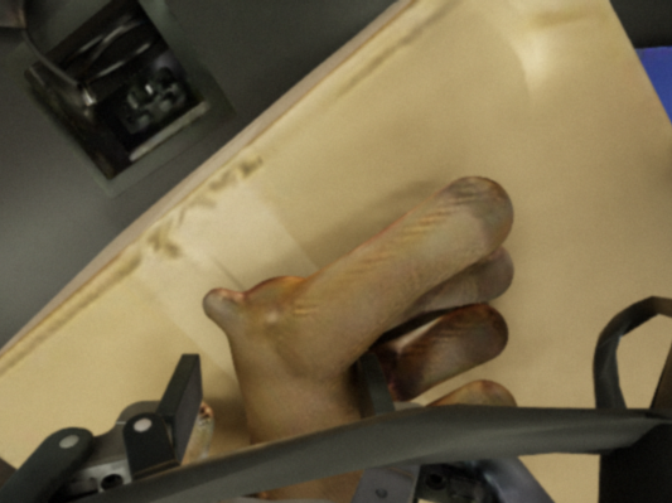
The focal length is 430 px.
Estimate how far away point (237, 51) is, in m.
0.40
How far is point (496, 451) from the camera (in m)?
0.04
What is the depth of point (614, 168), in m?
0.17
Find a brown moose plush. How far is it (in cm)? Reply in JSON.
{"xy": [298, 359], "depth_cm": 14.3}
